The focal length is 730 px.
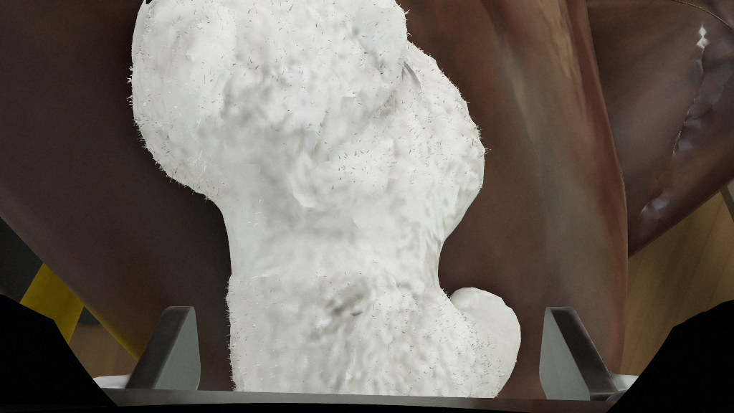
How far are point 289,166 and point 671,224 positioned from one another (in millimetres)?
395

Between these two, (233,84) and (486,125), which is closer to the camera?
(233,84)

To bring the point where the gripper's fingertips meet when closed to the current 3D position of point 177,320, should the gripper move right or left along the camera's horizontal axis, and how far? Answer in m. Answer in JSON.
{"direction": "left", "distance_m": 0.045}

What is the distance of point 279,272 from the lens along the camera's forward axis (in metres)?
0.19

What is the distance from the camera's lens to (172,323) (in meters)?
0.17

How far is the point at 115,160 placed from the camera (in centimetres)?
24.0

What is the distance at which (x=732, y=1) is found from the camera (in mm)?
485

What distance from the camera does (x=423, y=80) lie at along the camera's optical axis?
22.5 centimetres

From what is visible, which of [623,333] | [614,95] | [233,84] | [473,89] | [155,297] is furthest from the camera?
[614,95]

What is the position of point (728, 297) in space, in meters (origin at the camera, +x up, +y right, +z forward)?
(-0.171, 0.676, 1.366)

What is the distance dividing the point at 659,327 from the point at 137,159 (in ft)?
4.27

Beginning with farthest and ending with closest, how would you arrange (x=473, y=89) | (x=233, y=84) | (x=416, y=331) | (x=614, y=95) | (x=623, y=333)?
(x=614, y=95) → (x=623, y=333) → (x=473, y=89) → (x=416, y=331) → (x=233, y=84)

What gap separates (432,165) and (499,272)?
4.09 inches

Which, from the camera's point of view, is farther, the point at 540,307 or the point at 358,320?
the point at 540,307

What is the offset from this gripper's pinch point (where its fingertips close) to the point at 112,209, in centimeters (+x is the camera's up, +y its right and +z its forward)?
(2.7, -8.7, 5.3)

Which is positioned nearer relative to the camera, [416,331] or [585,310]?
[416,331]

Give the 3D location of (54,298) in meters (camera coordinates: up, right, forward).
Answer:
(-0.098, -0.332, 0.777)

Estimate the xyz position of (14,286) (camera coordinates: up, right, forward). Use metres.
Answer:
(-0.119, -0.525, 1.089)

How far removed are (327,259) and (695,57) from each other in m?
0.38

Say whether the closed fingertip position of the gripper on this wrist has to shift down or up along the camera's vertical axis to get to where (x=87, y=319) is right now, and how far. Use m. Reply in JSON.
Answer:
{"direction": "down", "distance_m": 0.146}

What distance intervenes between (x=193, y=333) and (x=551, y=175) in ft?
0.66

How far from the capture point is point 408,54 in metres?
0.23

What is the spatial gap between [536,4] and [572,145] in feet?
0.24

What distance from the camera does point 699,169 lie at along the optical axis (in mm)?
489

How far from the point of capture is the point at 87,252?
0.856 ft

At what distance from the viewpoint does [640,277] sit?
1.31m

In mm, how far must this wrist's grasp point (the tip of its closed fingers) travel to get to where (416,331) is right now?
17
